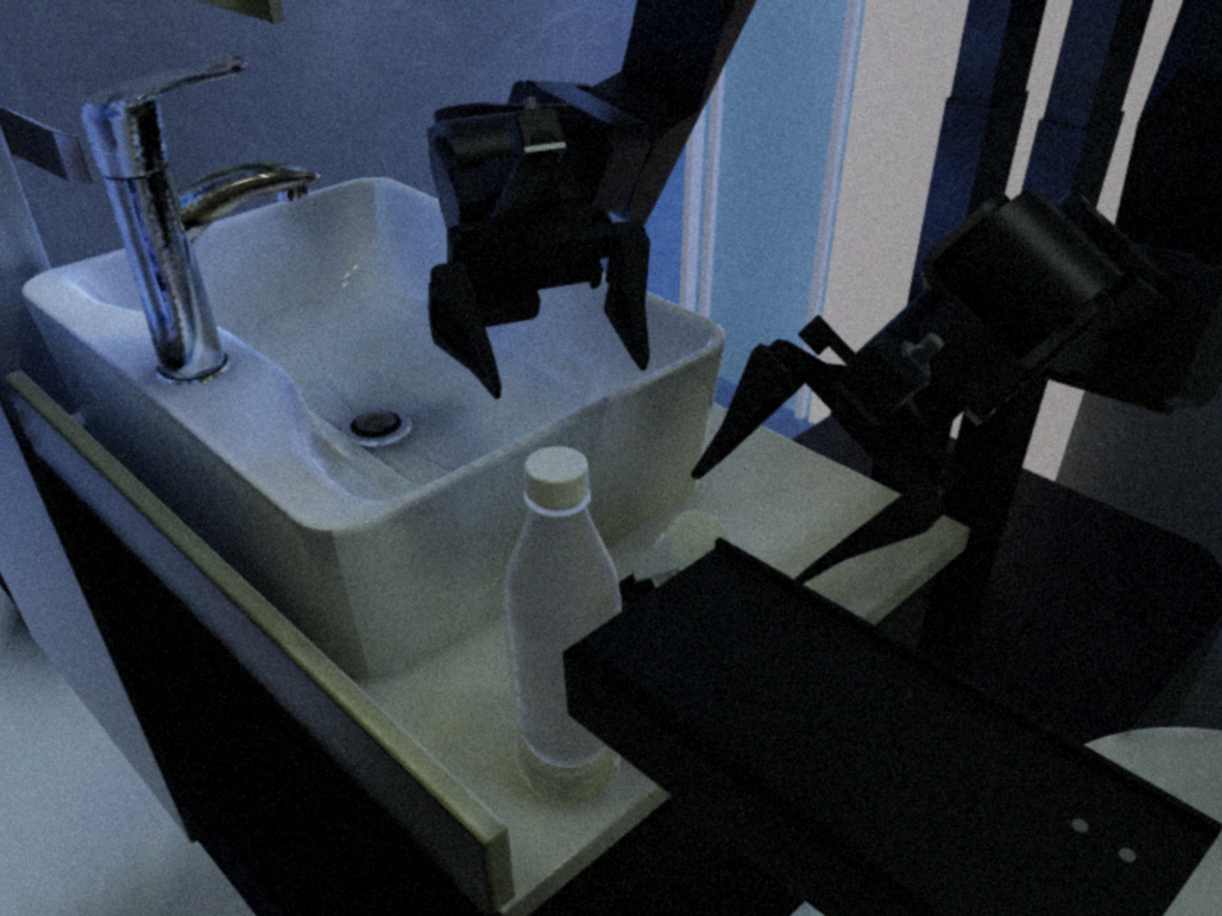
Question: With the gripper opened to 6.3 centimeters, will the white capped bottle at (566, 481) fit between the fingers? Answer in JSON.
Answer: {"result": true}

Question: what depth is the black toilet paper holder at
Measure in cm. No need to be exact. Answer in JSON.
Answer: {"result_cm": 35}

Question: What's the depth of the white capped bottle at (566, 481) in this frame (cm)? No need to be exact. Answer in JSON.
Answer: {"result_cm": 48}

